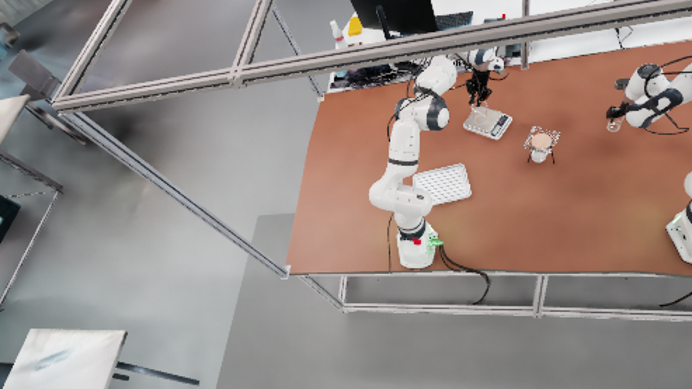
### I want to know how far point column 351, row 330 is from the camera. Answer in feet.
8.3 feet

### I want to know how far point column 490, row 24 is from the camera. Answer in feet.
2.4 feet

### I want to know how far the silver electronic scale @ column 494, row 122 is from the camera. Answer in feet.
6.7 feet

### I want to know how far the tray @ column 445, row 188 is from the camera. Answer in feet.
6.5 feet

